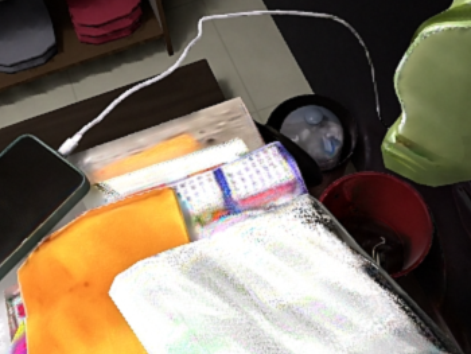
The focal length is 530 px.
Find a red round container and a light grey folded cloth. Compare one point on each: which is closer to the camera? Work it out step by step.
Red round container: at (404, 211), depth ≈ 151.7 cm
Light grey folded cloth: at (277, 319), depth ≈ 34.9 cm
Compare the depths: 34.9 < 151.7
Closer: light grey folded cloth
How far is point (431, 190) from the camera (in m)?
1.36
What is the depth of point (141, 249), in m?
0.38
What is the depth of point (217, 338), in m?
0.33
